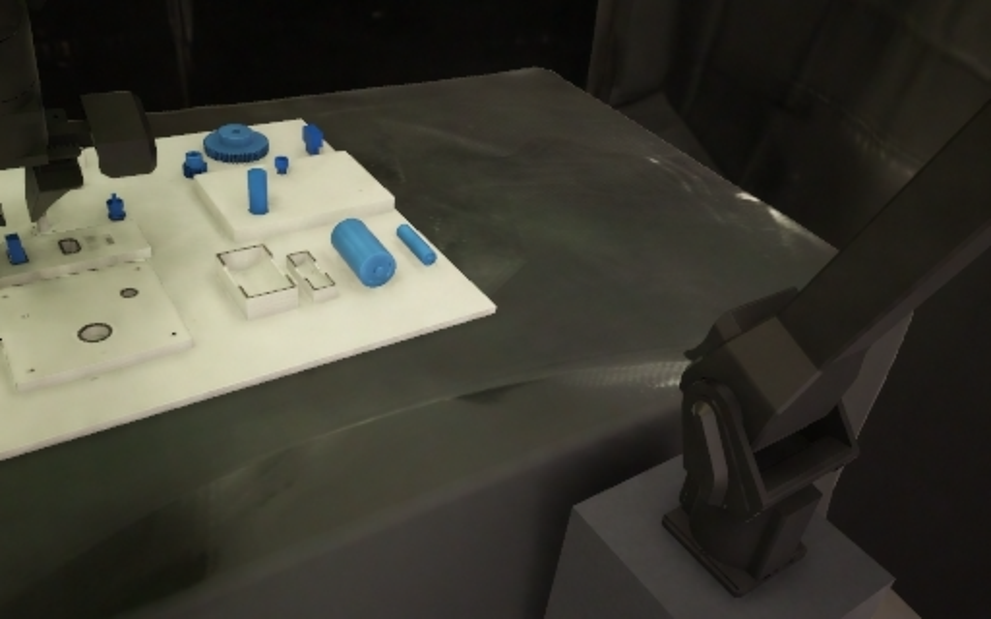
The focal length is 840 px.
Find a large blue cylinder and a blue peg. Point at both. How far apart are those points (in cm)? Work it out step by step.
Large blue cylinder: pixel (353, 238), depth ≈ 67.5 cm
Blue peg: pixel (260, 182), depth ≈ 70.3 cm
Difference across the image ≈ 9.6 cm
Depth difference = 70.3 - 67.5 = 2.8 cm
Straight-line distance = √(difference across the image² + depth difference²) = √(9.6² + 2.8²) = 10.0 cm
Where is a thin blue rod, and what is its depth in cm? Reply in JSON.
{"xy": [430, 260], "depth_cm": 70.6}
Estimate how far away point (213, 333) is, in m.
0.605
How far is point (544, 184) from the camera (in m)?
0.873
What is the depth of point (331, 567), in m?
0.491
